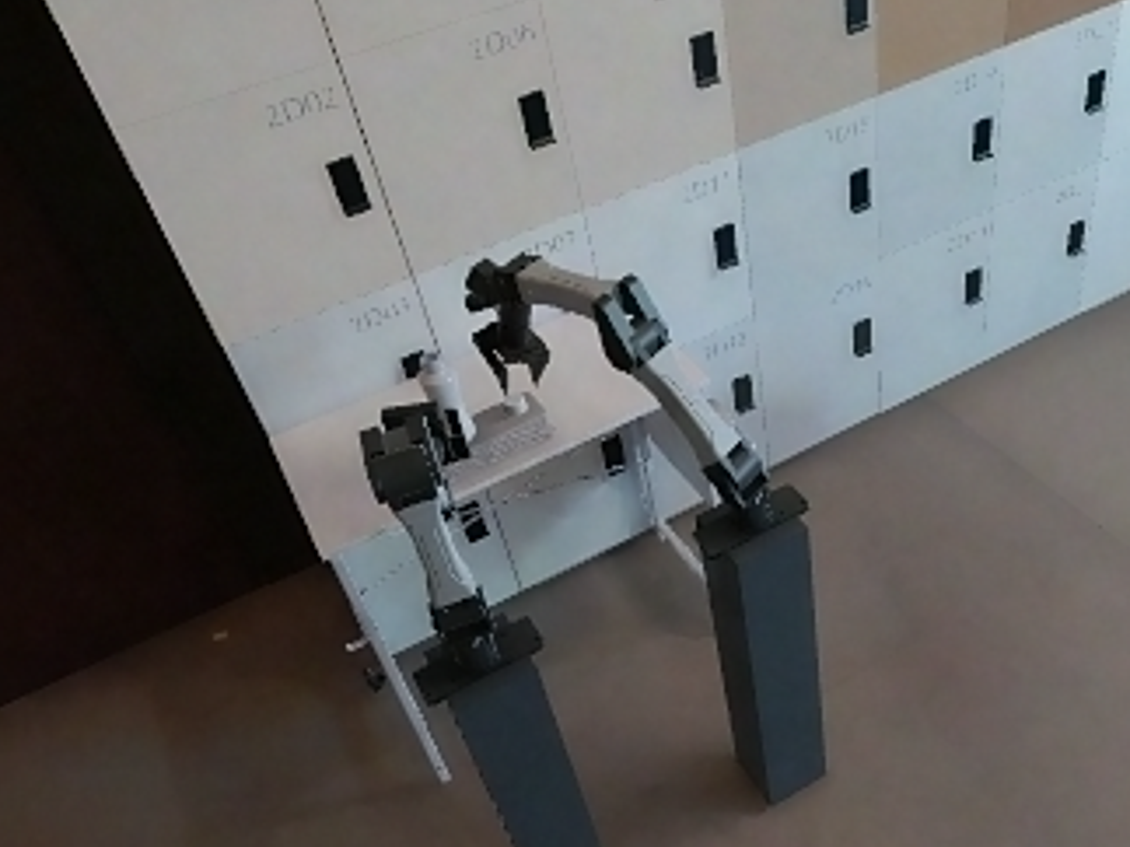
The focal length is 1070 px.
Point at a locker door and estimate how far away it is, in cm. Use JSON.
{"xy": [302, 246], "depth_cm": 198.7}
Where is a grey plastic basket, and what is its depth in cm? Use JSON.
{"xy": [533, 432], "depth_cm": 200.4}
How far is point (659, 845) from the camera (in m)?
2.216
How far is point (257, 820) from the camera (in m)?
2.382
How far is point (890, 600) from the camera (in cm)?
261.6
